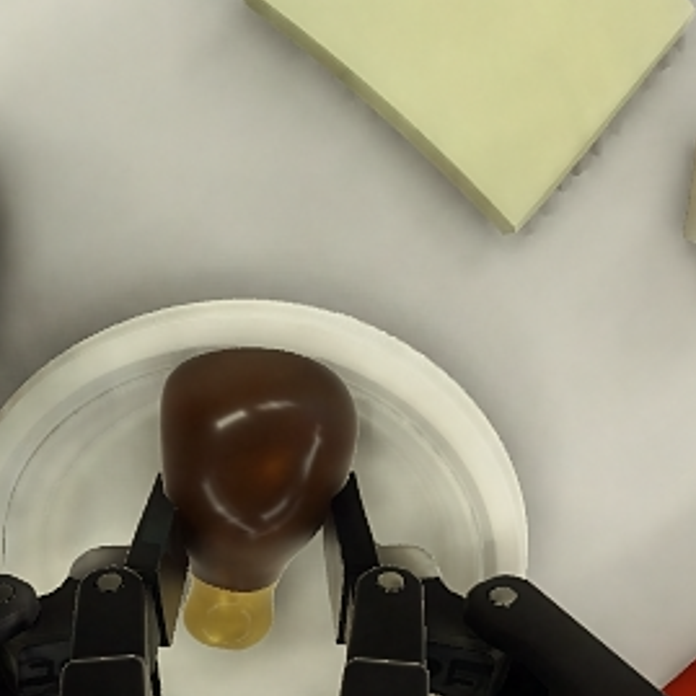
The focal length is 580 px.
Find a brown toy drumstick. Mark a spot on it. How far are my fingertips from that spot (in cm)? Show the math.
Where the fingertips would meet: pixel (257, 508), depth ≈ 13.9 cm
Brown toy drumstick: pixel (285, 425), depth ≈ 11.0 cm
Forward = object depth − fingertip depth = 11.0 − 13.9 = -2.9 cm
Right of the fingertips ≈ 0.6 cm
Down from the fingertips ≈ -2.3 cm
Total distance = √(forward² + right² + down²) = √((-2.9)² + 0.6² + (-2.3)²) = 3.7 cm
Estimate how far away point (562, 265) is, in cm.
12.9
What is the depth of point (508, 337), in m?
0.135
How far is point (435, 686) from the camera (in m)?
0.090
